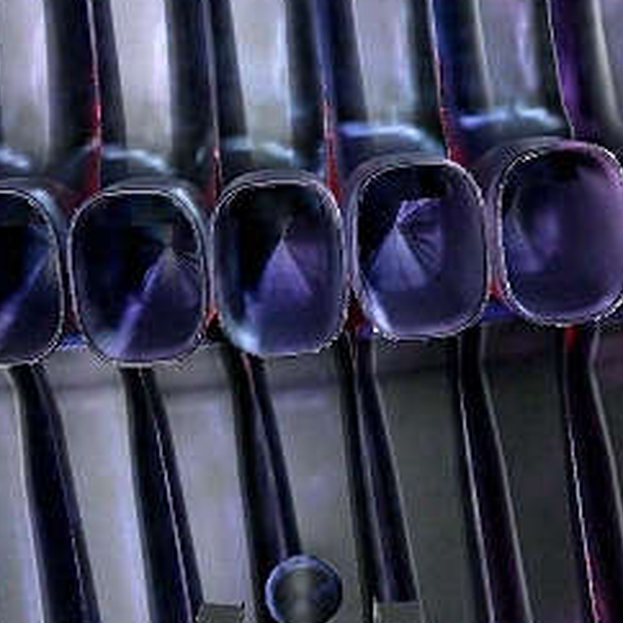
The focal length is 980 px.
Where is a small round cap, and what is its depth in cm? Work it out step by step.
Location: (289, 588)
Endpoints: (265, 593), (341, 593)
Apparent span = 341 - 265 = 76 px
Real span ≈ 1.7 cm
Distance from the camera = focal length × real span / apparent span = 980 × 1.7 / 76 = 21.9 cm
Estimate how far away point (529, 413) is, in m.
0.217
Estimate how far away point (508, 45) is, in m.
0.200
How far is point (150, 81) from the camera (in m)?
0.202
